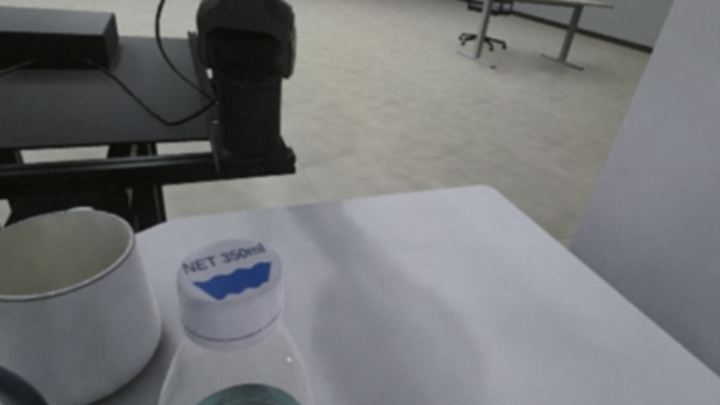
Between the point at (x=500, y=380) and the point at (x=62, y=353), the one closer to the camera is the point at (x=62, y=353).
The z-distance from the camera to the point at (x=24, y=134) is 563 millimetres.
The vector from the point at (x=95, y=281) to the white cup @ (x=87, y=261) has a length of 89 millimetres.
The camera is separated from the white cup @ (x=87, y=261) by 317 millimetres.
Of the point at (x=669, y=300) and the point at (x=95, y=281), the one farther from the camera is the point at (x=669, y=300).
